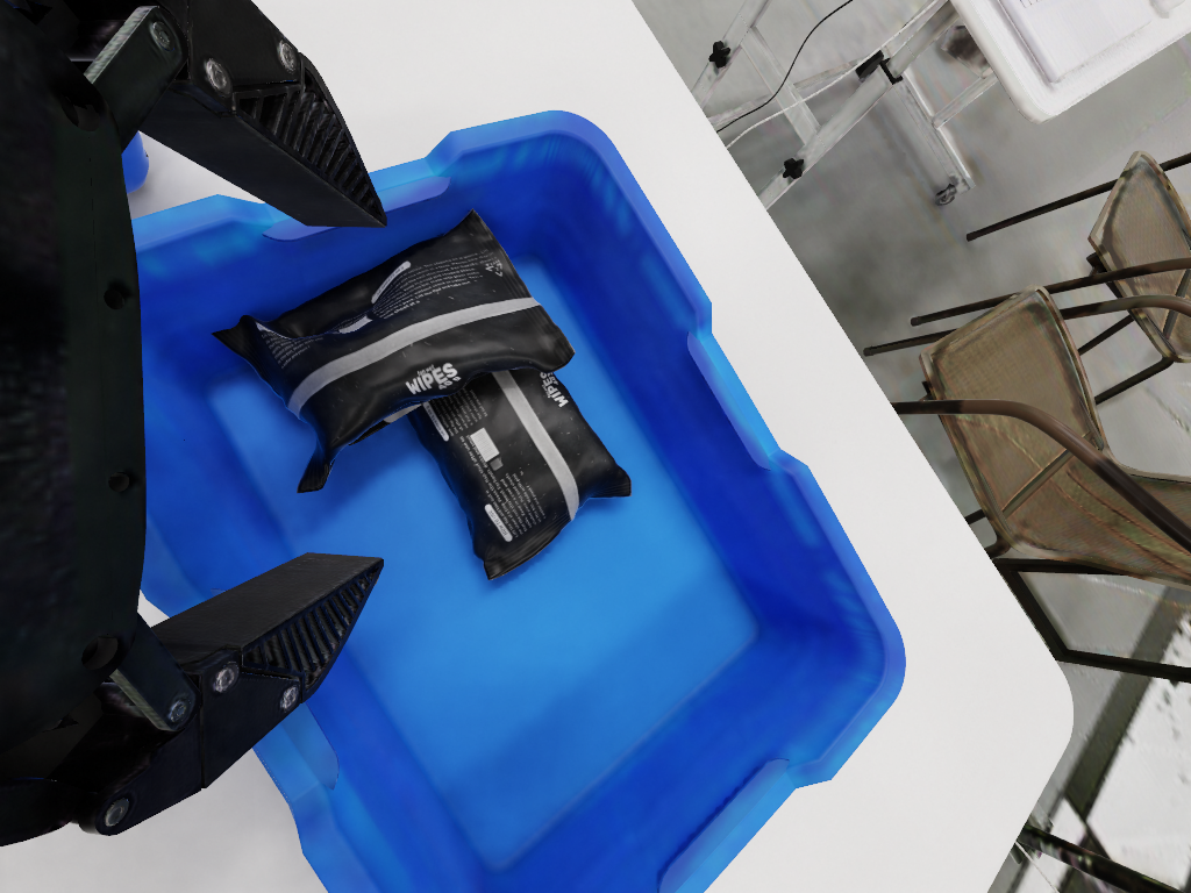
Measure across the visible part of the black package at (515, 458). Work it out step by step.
Actual size ≈ 7.4 cm
Edges: (453, 495), (585, 419)
Apparent size = √((585 − 453)² + (495 − 419)²) = 152 px
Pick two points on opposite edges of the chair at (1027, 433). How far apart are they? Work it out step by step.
Actual size ≈ 52.4 cm
Edges: (1027, 287), (1027, 554)
Apparent size = 554 − 287 = 267 px
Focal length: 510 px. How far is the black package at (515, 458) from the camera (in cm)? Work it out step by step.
Depth = focal length × actual size / apparent size = 510 × 7.4 / 152 = 24.8 cm
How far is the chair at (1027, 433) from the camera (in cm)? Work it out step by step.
Depth = focal length × actual size / apparent size = 510 × 52.4 / 267 = 100.1 cm
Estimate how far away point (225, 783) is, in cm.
21.2
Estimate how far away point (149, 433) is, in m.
0.179
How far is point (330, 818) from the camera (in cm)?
16.0
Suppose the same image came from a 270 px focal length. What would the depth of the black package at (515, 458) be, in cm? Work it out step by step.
Depth = focal length × actual size / apparent size = 270 × 7.4 / 152 = 13.1 cm
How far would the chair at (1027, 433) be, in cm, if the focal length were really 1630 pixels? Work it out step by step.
Depth = focal length × actual size / apparent size = 1630 × 52.4 / 267 = 319.9 cm
